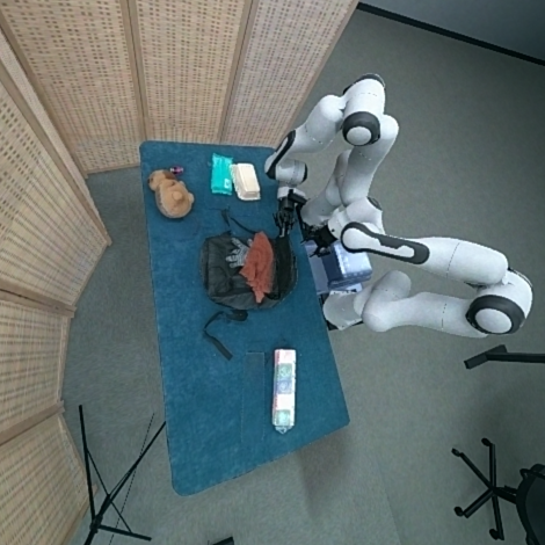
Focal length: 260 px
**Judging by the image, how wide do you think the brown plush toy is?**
Around 20 cm

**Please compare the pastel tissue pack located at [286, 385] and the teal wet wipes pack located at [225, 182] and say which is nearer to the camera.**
The pastel tissue pack

